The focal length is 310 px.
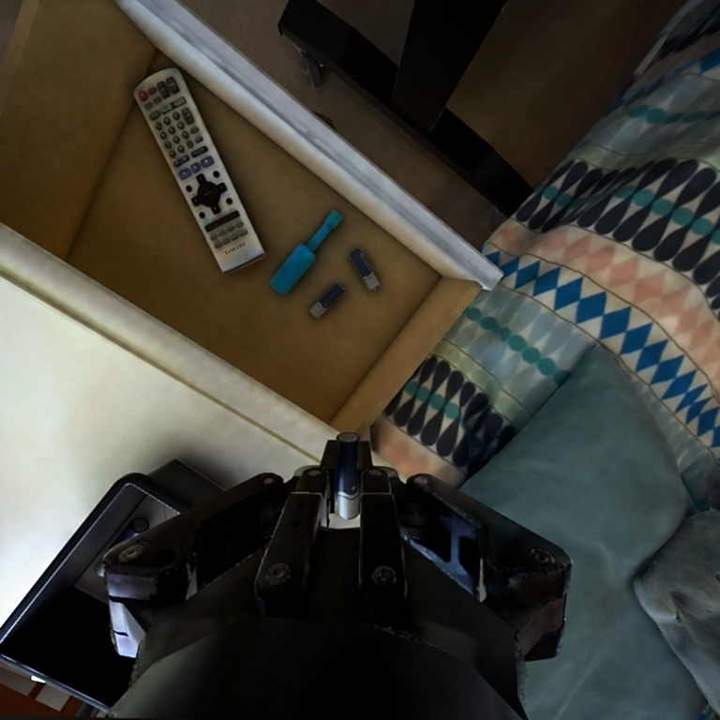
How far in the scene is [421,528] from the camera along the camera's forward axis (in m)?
0.12

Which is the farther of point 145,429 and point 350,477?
point 145,429

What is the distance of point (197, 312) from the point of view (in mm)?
378

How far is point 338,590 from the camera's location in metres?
0.08

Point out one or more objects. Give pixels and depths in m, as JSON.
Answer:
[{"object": "large battery", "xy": [357, 255], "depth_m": 0.349}, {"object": "silver remote control", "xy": [169, 100], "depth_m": 0.300}]

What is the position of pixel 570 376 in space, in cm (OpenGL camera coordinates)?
(20.6, -1.6, -30.3)

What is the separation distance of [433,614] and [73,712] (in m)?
1.40

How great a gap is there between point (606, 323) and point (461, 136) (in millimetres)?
553

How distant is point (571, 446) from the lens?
0.27m

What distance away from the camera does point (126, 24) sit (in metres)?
0.27

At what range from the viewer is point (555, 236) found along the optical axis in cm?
35.0

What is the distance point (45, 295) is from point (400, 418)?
0.32 m

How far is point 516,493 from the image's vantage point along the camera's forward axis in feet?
0.87

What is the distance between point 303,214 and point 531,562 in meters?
0.36

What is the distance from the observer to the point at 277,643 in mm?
40

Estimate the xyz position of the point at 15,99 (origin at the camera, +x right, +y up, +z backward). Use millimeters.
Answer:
(-258, 195, -232)

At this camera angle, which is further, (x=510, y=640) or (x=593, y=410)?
(x=593, y=410)

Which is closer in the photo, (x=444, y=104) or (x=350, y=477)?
(x=350, y=477)
